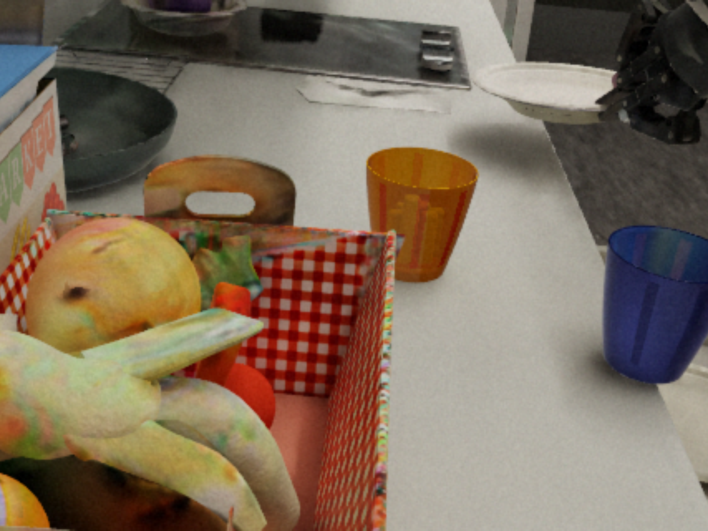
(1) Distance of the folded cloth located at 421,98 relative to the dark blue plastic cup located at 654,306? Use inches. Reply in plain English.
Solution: 22.5 inches
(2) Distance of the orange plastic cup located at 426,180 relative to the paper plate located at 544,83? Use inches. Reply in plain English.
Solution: 13.5 inches
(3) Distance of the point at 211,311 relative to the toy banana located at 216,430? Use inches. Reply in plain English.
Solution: 2.0 inches
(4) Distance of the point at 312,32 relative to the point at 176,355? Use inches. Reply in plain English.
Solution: 38.9 inches
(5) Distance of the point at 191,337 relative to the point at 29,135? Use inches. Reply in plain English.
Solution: 6.6 inches
